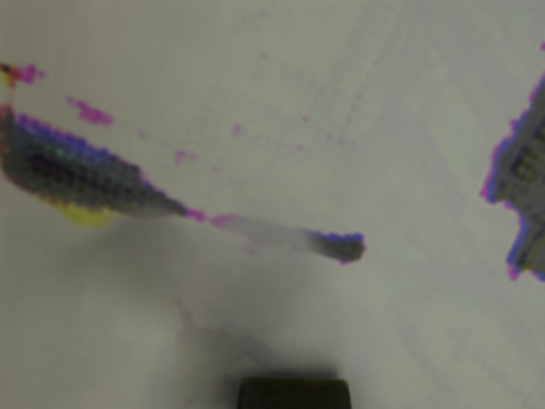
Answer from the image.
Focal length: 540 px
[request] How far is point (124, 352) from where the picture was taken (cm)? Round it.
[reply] 14 cm.
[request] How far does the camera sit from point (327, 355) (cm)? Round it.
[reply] 14 cm.
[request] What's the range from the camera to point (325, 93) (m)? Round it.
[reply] 0.12 m.
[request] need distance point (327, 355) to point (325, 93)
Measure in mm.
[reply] 66 mm.
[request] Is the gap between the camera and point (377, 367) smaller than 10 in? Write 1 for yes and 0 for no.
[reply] 1
